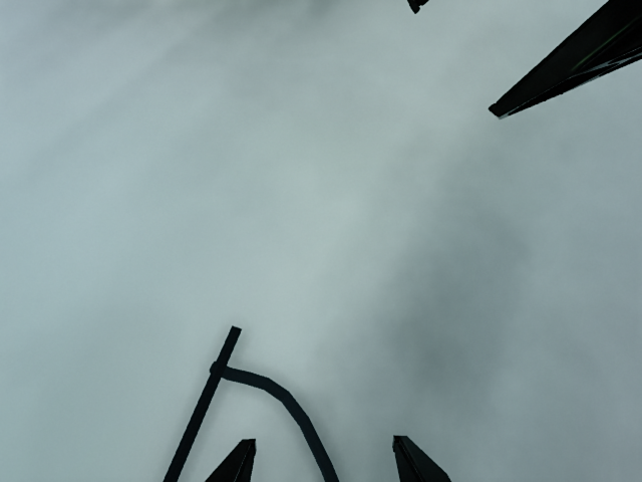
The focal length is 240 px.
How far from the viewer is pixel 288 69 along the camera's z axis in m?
0.20

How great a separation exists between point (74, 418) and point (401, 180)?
22.2 cm

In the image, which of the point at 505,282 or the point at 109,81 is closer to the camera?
the point at 505,282

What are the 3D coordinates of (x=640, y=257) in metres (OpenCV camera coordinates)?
(0.191, 0.010, 0.143)

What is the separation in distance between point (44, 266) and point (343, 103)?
22.6 cm

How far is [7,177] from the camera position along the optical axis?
167 millimetres

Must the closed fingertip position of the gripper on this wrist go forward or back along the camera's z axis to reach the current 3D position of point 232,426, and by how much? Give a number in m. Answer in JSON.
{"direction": "forward", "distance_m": 0.032}

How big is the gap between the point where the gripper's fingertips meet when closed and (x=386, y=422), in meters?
0.05

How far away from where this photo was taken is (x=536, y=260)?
0.14m

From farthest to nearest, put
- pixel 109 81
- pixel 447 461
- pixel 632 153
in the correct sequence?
pixel 109 81, pixel 632 153, pixel 447 461

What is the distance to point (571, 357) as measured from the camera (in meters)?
0.12

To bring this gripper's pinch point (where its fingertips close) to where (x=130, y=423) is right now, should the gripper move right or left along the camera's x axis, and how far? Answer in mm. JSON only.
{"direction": "left", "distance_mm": 95}

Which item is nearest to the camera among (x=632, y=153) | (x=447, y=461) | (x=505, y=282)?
(x=447, y=461)

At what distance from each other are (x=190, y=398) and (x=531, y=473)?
163 mm

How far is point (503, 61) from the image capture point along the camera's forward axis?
0.20 meters

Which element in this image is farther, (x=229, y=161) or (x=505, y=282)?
(x=229, y=161)

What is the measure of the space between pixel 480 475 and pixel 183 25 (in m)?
0.39

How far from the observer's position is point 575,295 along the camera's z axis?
13.5cm

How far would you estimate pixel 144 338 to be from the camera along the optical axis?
0.13 meters

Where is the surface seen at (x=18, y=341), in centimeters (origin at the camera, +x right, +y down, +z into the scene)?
(-16.3, 5.4, 12.9)

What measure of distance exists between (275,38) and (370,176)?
168 mm

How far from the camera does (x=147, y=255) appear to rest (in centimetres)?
14.6

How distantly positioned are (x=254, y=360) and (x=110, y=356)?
2.99 inches

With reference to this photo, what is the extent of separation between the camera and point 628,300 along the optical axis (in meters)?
0.13

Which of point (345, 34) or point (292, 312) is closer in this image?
point (292, 312)

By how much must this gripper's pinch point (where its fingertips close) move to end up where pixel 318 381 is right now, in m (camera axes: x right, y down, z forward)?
(-0.004, 0.001, 0.038)

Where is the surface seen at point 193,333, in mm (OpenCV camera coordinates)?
(-69, 50, 130)
